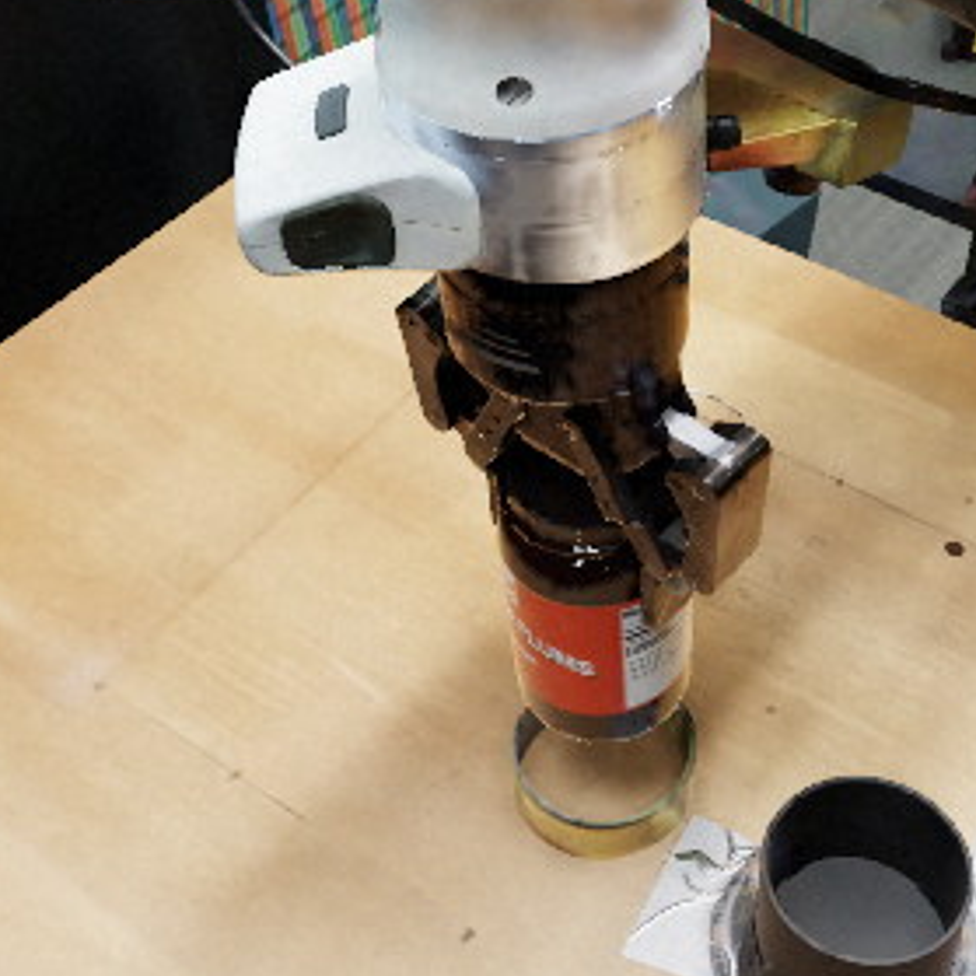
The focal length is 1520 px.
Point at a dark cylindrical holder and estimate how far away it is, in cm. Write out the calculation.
Pixel: (851, 932)
Edge pixels: (752, 900), (961, 946)
Size in the image = √((961 - 752)² + (946 - 900)²) = 214 px
Real size ≈ 7.9 cm
Distance = focal length × real size / size in the image = 1520 × 7.9 / 214 = 56.1 cm
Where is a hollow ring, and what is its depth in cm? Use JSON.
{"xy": [547, 816], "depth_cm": 63.5}
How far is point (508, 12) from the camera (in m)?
0.347
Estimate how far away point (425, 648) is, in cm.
72.0
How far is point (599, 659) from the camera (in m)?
0.560
